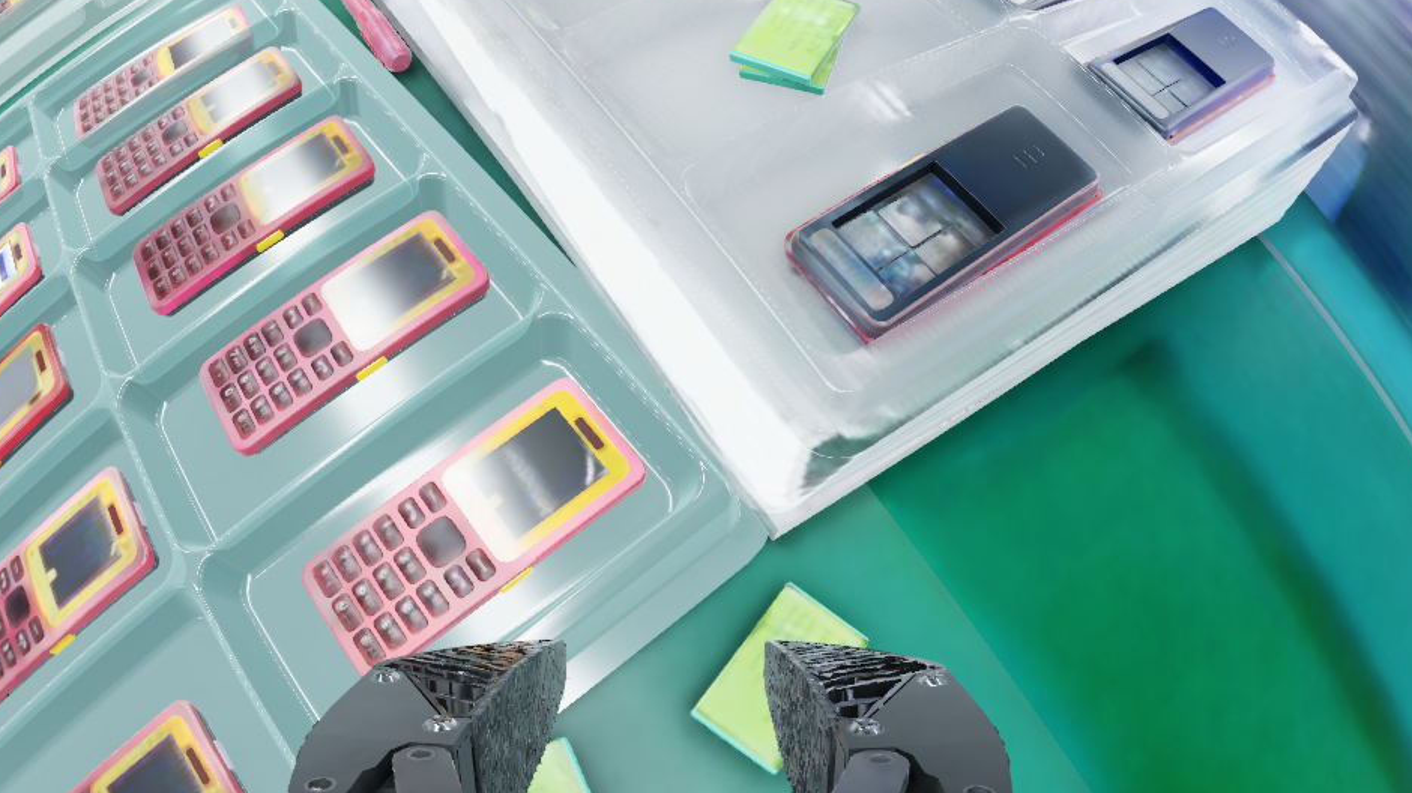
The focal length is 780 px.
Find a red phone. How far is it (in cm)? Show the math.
Pixel: (392, 572)
Edge pixels: (331, 630), (612, 425)
Size in the image = √((612 − 331)² + (630 − 425)²) = 348 px
Physical size ≈ 11.9 cm
Distance = focal length × physical size ÷ size in the image = 780 × 11.9 ÷ 348 = 26.7 cm
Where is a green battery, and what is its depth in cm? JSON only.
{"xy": [792, 33], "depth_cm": 27.5}
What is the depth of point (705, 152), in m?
0.25
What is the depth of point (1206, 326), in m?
0.32
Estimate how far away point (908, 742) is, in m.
0.10
